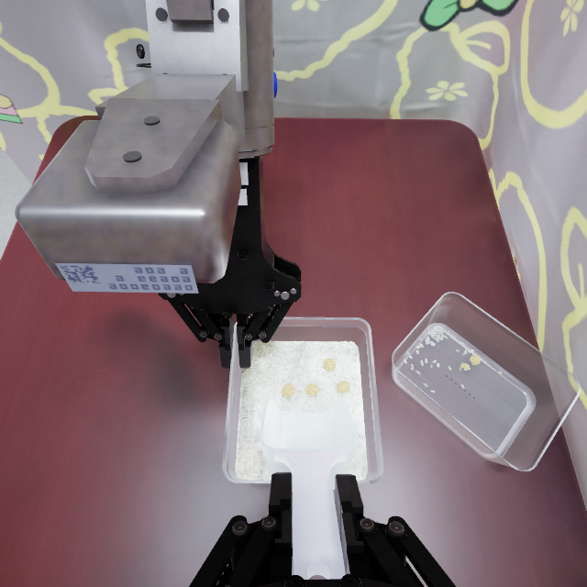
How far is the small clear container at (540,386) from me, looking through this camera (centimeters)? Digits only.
37.4
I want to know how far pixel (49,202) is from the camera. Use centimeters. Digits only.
8.8
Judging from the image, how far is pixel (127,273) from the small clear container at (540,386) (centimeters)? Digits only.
40.2
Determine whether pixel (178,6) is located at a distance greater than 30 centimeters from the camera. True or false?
false
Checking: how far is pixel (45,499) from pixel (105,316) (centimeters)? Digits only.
17.6
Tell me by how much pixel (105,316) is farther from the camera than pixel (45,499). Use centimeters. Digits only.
8.1
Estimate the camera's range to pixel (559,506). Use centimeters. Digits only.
34.4
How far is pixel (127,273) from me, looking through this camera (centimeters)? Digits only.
9.9
